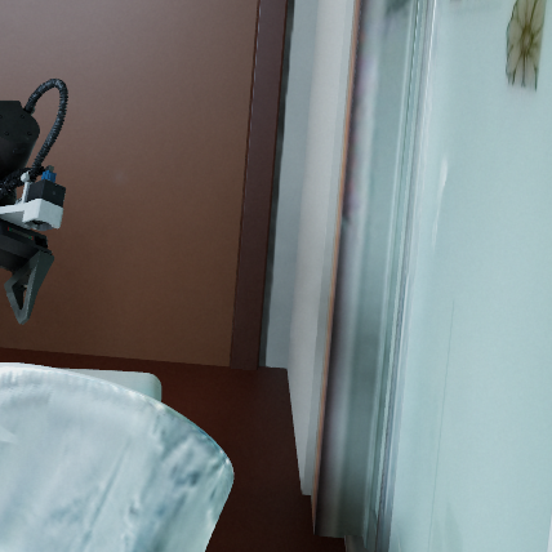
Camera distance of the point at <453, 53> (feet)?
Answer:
4.0 feet
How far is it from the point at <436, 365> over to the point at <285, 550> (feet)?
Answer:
3.1 feet
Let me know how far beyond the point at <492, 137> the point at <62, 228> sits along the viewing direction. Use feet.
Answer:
6.5 feet
